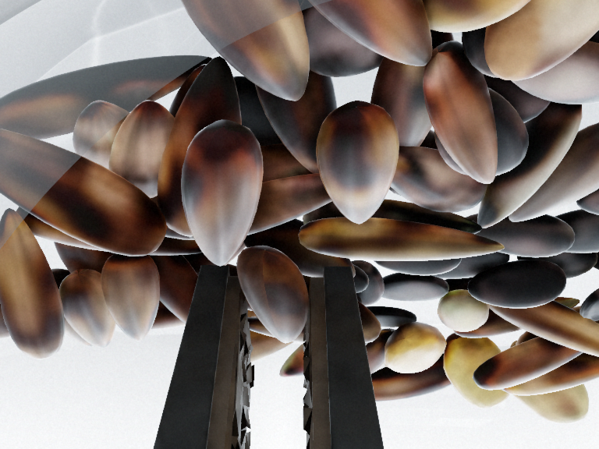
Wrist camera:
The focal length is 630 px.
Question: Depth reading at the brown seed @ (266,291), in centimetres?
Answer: 8.5

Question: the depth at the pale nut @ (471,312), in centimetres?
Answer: 11.0

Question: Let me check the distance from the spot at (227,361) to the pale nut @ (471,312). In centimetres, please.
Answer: 4.9

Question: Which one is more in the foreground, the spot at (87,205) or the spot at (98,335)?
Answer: spot at (87,205)

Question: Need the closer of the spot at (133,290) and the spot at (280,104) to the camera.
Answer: spot at (280,104)

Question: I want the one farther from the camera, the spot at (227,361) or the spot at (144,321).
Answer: spot at (144,321)

